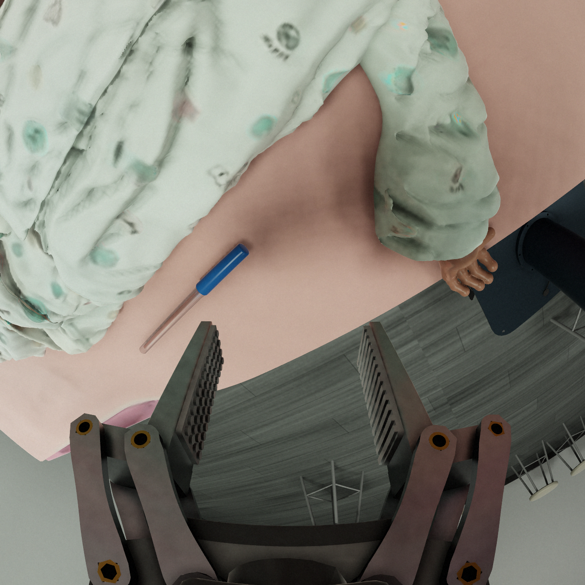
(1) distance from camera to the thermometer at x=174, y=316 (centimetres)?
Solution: 19.3
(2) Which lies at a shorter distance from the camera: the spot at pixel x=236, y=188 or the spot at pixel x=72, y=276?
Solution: spot at pixel x=72, y=276
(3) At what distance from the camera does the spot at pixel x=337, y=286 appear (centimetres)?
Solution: 19.0
